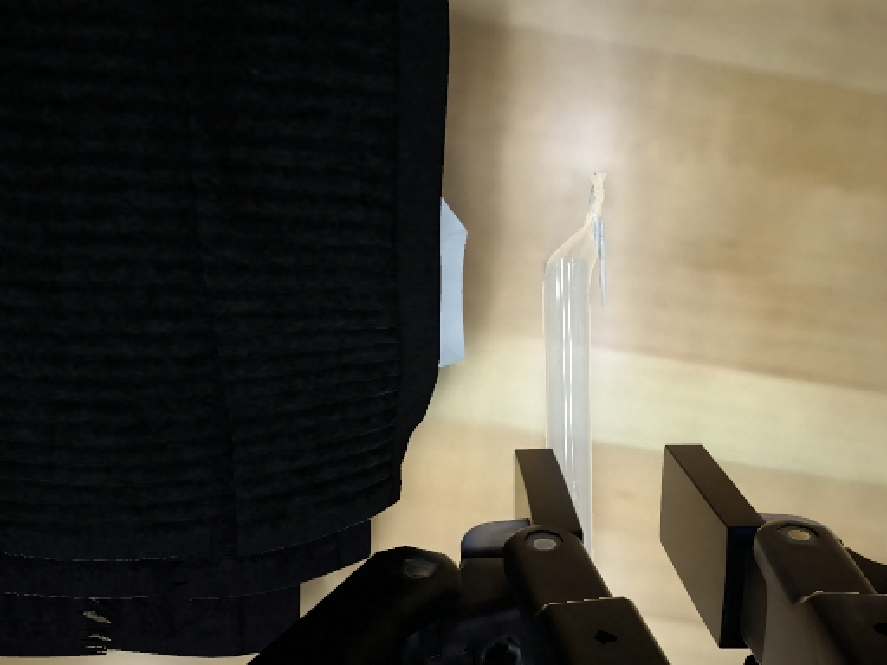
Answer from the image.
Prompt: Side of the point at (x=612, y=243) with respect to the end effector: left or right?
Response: Right

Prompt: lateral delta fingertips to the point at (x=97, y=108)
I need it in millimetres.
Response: 106mm left

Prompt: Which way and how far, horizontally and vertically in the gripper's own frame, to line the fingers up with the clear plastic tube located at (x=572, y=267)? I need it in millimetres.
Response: 1mm right, 37mm up

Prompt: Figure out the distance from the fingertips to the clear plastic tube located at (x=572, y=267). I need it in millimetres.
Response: 66mm

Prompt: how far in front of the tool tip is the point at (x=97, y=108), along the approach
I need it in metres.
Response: 0.035m

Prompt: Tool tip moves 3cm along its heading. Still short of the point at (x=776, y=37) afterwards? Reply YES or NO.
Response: YES

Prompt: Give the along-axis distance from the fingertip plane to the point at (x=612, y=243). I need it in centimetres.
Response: 6.9cm

